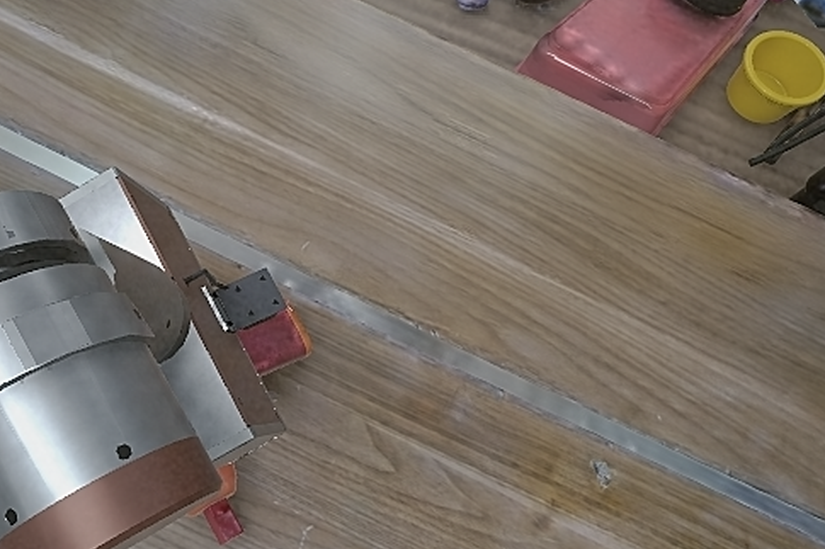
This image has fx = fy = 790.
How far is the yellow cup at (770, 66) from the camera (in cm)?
77.0
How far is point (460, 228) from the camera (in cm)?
64.9
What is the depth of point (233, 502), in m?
0.569
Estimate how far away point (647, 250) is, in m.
0.655
